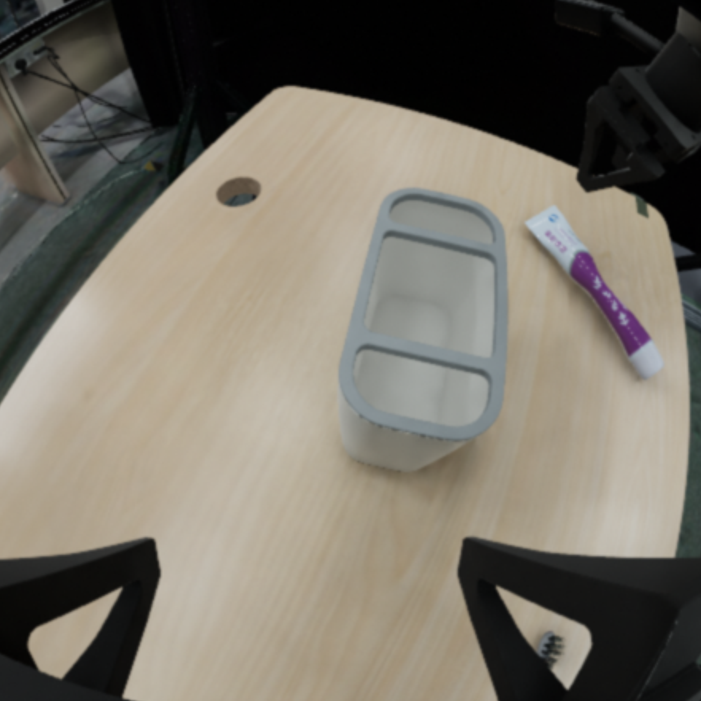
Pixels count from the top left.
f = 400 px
Compute the x-y correction (end-effector frame, no approach) needed to point the gripper at the toothbrush holder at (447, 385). (in cm) Answer: right: 10.0 cm, up: 2.0 cm
Which way is the point at (539, 253) from the hand, and how far along each of the hand's axes (cm)? Answer: right: 23.3 cm, up: 13.3 cm, forward: 25.3 cm
What forward advance puts the fingertips level with the toothbrush holder (cm)? Answer: 17.3 cm
How far to the side of the end effector does the point at (514, 353) lie (cm)? Answer: right: 16.9 cm
What forward advance puts the fingertips level with the point at (514, 353) (cm)? Answer: 19.8 cm
Can you tell me how I should move the hand, sideways, vertically and forward or back, to get to the point at (666, 65) (cm)? Answer: right: 22.2 cm, up: 22.7 cm, forward: 4.2 cm
